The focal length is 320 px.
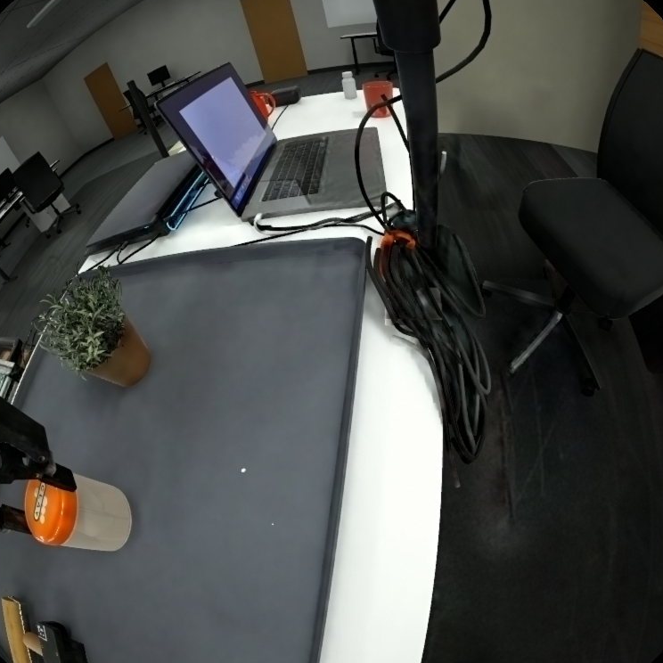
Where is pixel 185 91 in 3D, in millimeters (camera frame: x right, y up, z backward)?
(-243, 404, -384)

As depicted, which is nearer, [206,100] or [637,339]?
[206,100]

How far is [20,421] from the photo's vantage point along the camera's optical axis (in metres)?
0.128

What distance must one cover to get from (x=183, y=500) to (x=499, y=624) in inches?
40.36

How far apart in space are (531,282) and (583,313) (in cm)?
32.3

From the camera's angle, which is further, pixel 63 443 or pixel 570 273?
pixel 570 273

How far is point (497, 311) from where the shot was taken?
1196mm

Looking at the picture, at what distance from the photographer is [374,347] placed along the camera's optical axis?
0.336 meters

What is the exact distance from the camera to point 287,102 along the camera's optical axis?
0.932 metres

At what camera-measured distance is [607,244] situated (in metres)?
0.611

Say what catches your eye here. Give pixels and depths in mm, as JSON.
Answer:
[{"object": "black case", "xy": [286, 98], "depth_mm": 919}, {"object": "green plant", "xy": [121, 347], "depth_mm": 310}, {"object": "grey laptop", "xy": [238, 131], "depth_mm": 532}, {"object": "cable coil", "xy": [485, 411], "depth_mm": 295}, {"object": "jar", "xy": [114, 519], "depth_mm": 199}]

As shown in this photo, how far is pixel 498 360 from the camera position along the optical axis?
1.078 meters

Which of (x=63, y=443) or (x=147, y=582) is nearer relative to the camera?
(x=147, y=582)

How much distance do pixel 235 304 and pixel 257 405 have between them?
151mm

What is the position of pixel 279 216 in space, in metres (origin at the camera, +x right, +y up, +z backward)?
(-0.088, 0.193, -0.506)

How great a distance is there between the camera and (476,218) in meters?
1.544

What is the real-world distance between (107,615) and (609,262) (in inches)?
45.53

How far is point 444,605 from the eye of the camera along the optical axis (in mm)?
654
